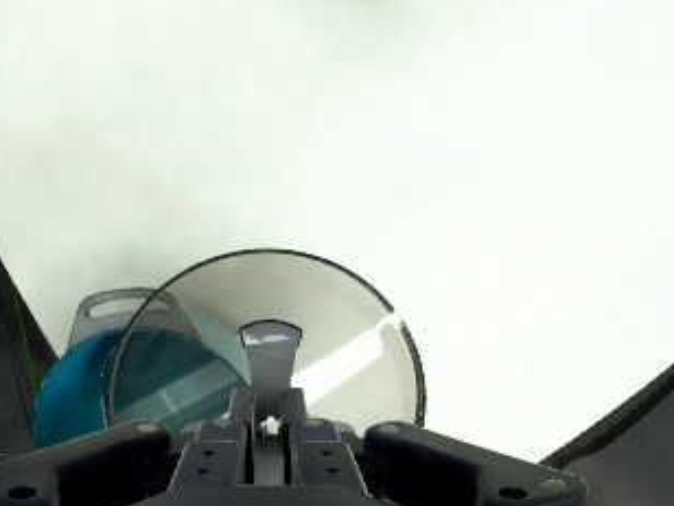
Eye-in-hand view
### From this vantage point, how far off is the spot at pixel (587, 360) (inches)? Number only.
14.5

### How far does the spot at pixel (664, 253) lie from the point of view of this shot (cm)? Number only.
36.8

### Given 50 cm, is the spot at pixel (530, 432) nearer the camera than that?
Yep.

